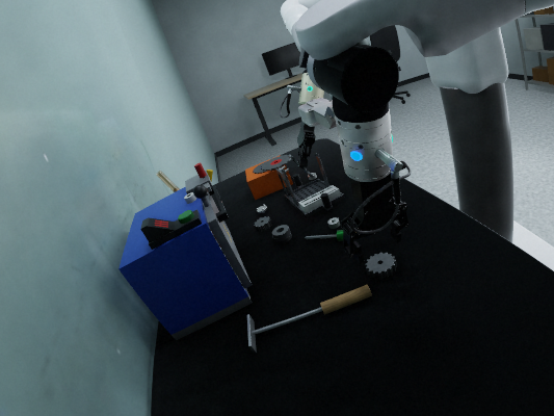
the large gear located at column 383, row 269 further from lens than the orange block located at column 261, row 189
Write 1 for yes and 0 for no.
=> 0
The large gear located at column 383, row 269 from the blue boxy machine located at column 173, row 251, distance? Measure in centimetres. Number only.
=> 30.7
How far away from the viewer does the grey holder located at column 308, row 199 sit? Measure in centimetres. Number only.
=> 70.6
What's the distance from my viewpoint to the surface at column 158, row 379? Measure in centimetres. Number only.
=> 42.2
The blue boxy machine located at column 173, row 251 and the surface at column 258, row 257: how much farther off is the second one? Measure in centimetres. Number only.
=> 18.7
The surface at column 480, row 66 farther than the surface at column 46, row 302 by? Measure in centimetres. Number only.
=> 22.7
At what distance from the camera does the surface at column 193, row 285 appear? Measure in centimetres. Number only.
=> 46.2
